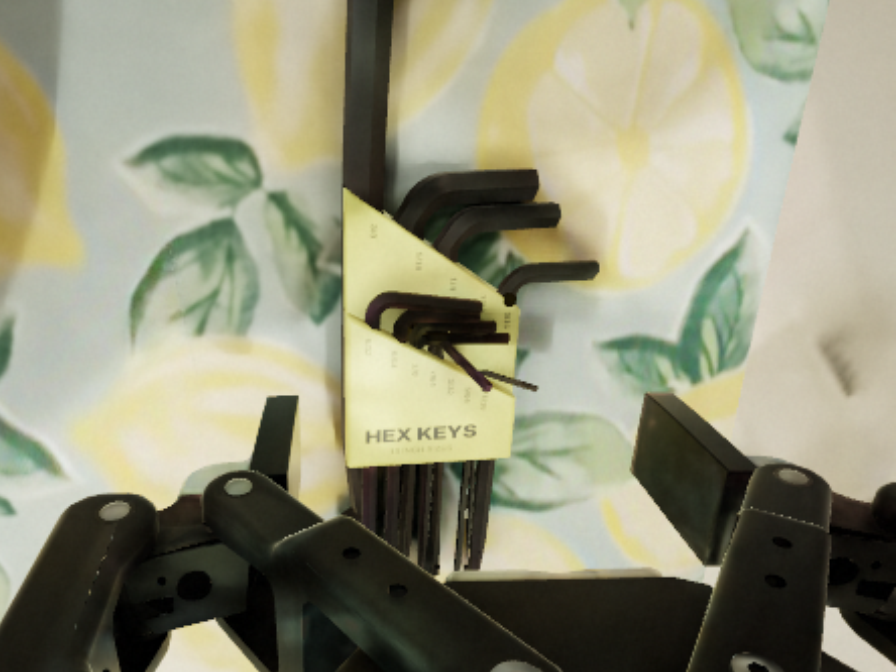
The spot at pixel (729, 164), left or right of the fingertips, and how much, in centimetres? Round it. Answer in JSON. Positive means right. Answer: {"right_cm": 8}
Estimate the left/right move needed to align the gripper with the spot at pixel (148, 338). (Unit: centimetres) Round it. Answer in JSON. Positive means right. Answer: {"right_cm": -9}
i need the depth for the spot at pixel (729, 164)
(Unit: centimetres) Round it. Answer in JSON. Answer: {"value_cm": 19}
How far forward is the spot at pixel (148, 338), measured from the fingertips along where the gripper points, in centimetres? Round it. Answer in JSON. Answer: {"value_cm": 4}
